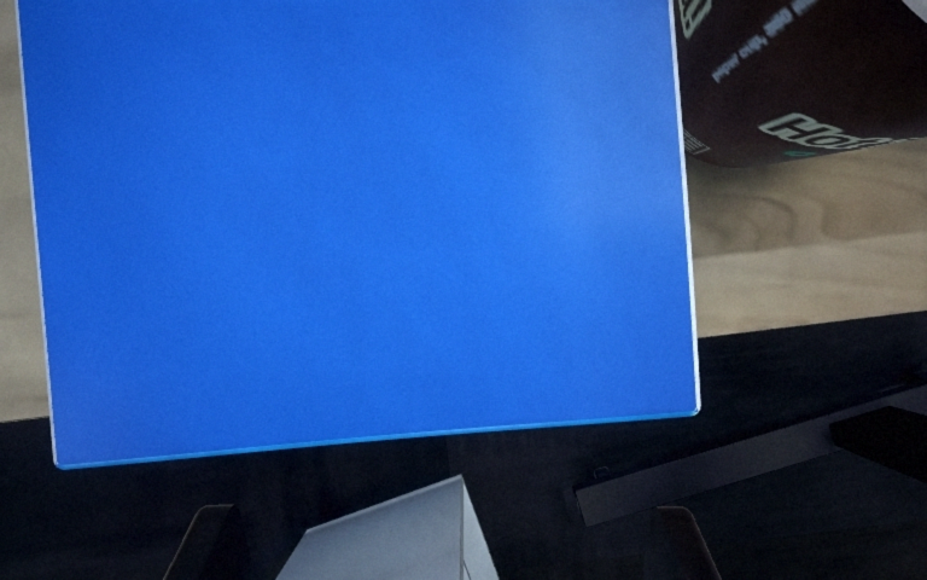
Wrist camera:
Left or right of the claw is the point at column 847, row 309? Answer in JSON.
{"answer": "right"}
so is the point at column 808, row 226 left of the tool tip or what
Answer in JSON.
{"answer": false}
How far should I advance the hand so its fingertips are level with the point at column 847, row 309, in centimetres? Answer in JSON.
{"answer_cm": 5.0}
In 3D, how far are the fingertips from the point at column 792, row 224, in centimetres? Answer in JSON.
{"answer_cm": 12.7}
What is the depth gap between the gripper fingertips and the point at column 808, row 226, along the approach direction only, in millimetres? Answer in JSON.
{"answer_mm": 60}
